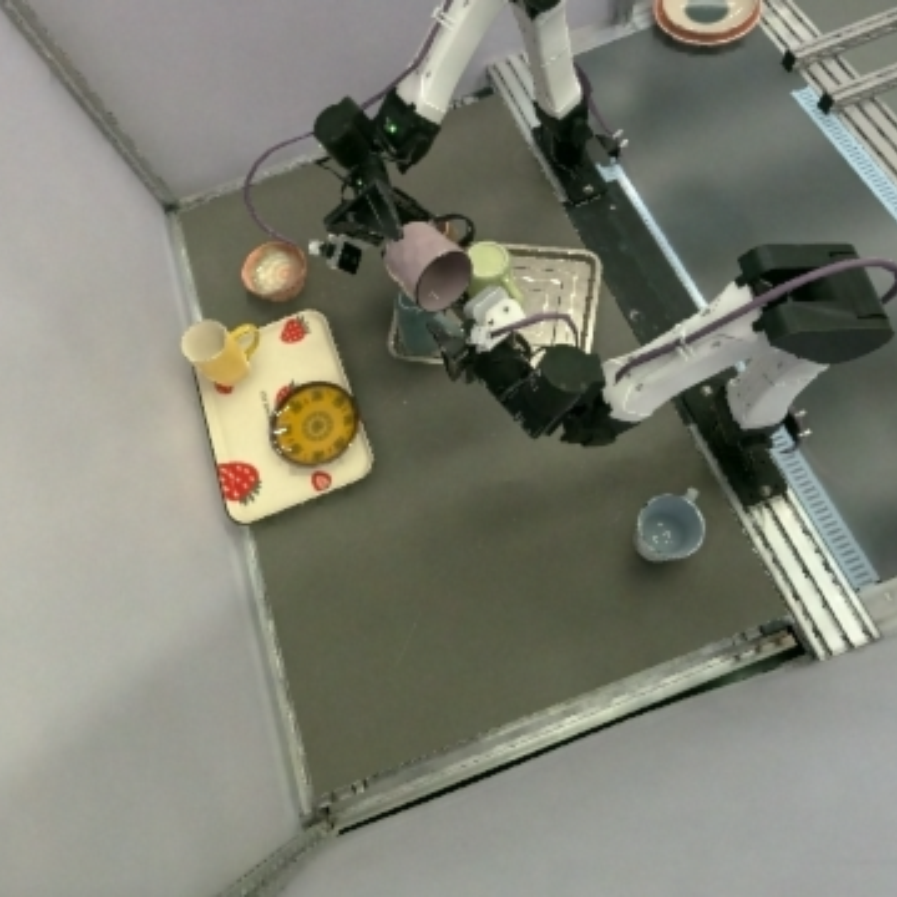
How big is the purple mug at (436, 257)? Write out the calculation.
Real size ≈ 11.6 cm
Edges: (402, 286), (474, 227)
Size in the image = √((474 − 402)² + (286 − 227)²) = 93 px
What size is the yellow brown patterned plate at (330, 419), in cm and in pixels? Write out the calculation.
Real size ≈ 15.3 cm
Edges: (269, 424), (358, 424)
Size in the image = 358 − 269 = 89 px
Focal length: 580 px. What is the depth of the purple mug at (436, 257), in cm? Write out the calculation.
Distance from the camera = focal length × real size ÷ size in the image = 580 × 11.6 ÷ 93 = 72.3 cm
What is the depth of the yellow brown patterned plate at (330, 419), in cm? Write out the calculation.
Distance from the camera = focal length × real size ÷ size in the image = 580 × 15.3 ÷ 89 = 99.7 cm
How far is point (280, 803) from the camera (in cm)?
78.9
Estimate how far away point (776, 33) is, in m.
1.174
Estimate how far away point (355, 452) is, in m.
0.964
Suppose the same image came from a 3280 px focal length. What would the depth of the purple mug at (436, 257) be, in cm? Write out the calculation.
Distance from the camera = focal length × real size ÷ size in the image = 3280 × 11.6 ÷ 93 = 409.1 cm
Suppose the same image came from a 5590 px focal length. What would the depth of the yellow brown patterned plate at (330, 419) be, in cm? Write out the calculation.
Distance from the camera = focal length × real size ÷ size in the image = 5590 × 15.3 ÷ 89 = 961.0 cm
